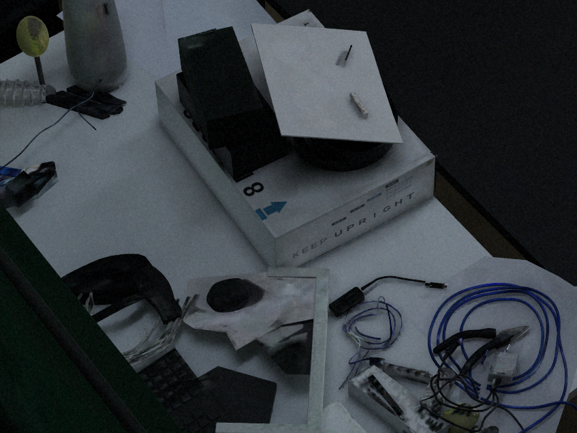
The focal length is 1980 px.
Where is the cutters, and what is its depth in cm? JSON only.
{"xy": [511, 335], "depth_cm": 334.5}
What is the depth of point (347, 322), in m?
3.373
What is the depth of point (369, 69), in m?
3.500
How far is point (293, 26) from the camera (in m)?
3.538
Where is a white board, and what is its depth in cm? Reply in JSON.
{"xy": [309, 87], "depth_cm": 341.6}
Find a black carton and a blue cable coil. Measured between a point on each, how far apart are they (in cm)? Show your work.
Black carton: pixel (237, 112), depth ≈ 332.1 cm
Blue cable coil: pixel (557, 319), depth ≈ 334.8 cm
Gap across the image ≈ 64.3 cm
Depth gap = 334.8 - 332.1 = 2.7 cm
Total distance = √(gap across the image² + depth gap²) = √(64.3² + 2.7²) = 64.4 cm
